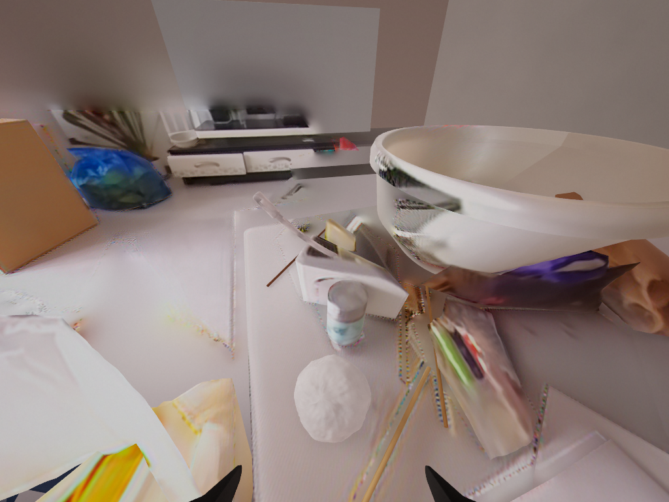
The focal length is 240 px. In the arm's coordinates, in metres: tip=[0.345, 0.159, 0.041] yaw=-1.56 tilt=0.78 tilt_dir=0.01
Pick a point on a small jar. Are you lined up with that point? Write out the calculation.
Small jar: at (350, 329)
Going straight down, the gripper lands at: (333, 483)
Offset right in the image: about 0.018 m
Offset up in the image: about 0.123 m
Image right, in the arm's axes = (cos(yaw), sin(yaw)) = (cos(-1.56), sin(-1.56)) = (0.011, -1.000)
Image up, in the arm's axes = (-sin(yaw), cos(yaw)) = (1.000, 0.011)
Move = offset right * image right + offset up * image up = 0.018 * (0.011, -1.000) + 0.123 * (1.000, 0.011) = (0.123, -0.017) m
Goal = tip + move = (0.345, 0.159) + (0.123, -0.017) = (0.468, 0.142) m
Length of the move = sqrt(0.123^2 + (-0.017)^2) = 0.124 m
Lined up (within 0.02 m)? 0.124 >= 0.02, so no
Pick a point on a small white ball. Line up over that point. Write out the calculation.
Small white ball: at (338, 415)
Going straight down, the gripper lands at: (333, 483)
Offset right in the image: about 0.003 m
Offset up in the image: about 0.030 m
Image right, in the arm's axes = (cos(yaw), sin(yaw)) = (cos(-1.56), sin(-1.56)) = (0.011, -1.000)
Image up, in the arm's axes = (-sin(yaw), cos(yaw)) = (1.000, 0.011)
Move = offset right * image right + offset up * image up = 0.003 * (0.011, -1.000) + 0.030 * (1.000, 0.011) = (0.030, -0.003) m
Goal = tip + move = (0.345, 0.159) + (0.030, -0.003) = (0.375, 0.156) m
Length of the move = sqrt(0.030^2 + (-0.003)^2) = 0.030 m
Lined up before moving (within 0.02 m)? 0.030 >= 0.02, so no
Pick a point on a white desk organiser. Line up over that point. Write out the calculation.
White desk organiser: at (315, 277)
Going straight down, the gripper lands at: (333, 483)
Offset right in the image: about -0.026 m
Offset up in the image: about 0.189 m
Image right, in the arm's axes = (cos(yaw), sin(yaw)) = (cos(-1.56), sin(-1.56)) = (0.011, -1.000)
Image up, in the arm's axes = (-sin(yaw), cos(yaw)) = (1.000, 0.011)
Move = offset right * image right + offset up * image up = -0.026 * (0.011, -1.000) + 0.189 * (1.000, 0.011) = (0.189, 0.028) m
Goal = tip + move = (0.345, 0.159) + (0.189, 0.028) = (0.534, 0.187) m
Length of the move = sqrt(0.189^2 + 0.028^2) = 0.191 m
Lined up before moving (within 0.02 m)? 0.191 >= 0.02, so no
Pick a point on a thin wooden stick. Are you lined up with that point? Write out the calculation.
Thin wooden stick: at (374, 480)
Going straight down, the gripper lands at: (333, 483)
Offset right in the image: about 0.033 m
Offset up in the image: about 0.002 m
Image right, in the arm's axes = (cos(yaw), sin(yaw)) = (cos(-1.56), sin(-1.56)) = (0.011, -1.000)
Image up, in the arm's axes = (-sin(yaw), cos(yaw)) = (1.000, 0.011)
Move = offset right * image right + offset up * image up = 0.033 * (0.011, -1.000) + 0.002 * (1.000, 0.011) = (0.002, -0.033) m
Goal = tip + move = (0.345, 0.159) + (0.002, -0.033) = (0.347, 0.126) m
Length of the move = sqrt(0.002^2 + (-0.033)^2) = 0.033 m
Lined up (within 0.02 m)? 0.033 >= 0.02, so no
